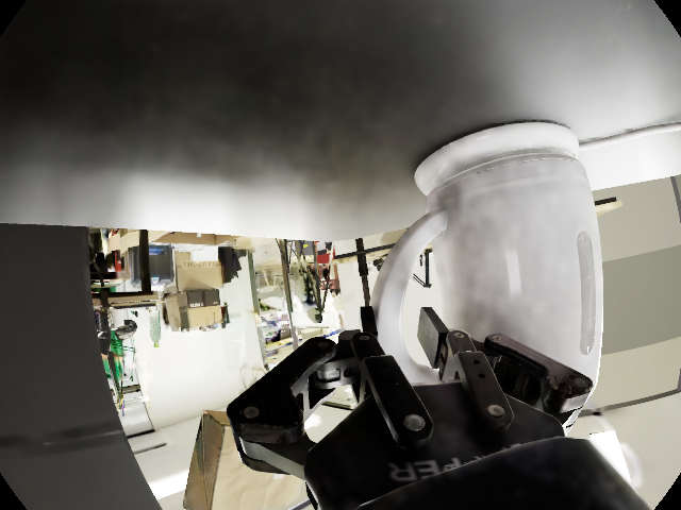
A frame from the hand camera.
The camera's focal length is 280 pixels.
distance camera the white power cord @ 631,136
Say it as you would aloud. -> eleven centimetres
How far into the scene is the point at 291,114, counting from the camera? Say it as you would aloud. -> eleven centimetres
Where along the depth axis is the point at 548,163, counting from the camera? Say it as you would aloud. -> twelve centimetres
